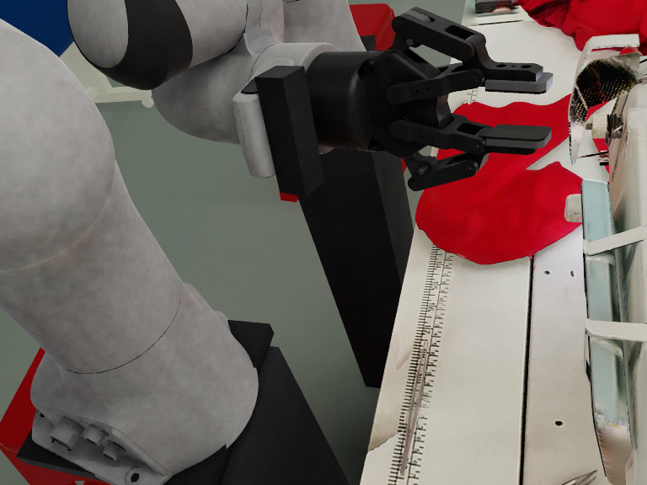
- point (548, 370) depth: 51.1 centimeters.
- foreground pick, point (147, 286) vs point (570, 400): Point (147, 286).
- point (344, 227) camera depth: 102.2 centimeters.
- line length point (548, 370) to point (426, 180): 19.3 centimeters.
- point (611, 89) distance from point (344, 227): 63.8 centimeters.
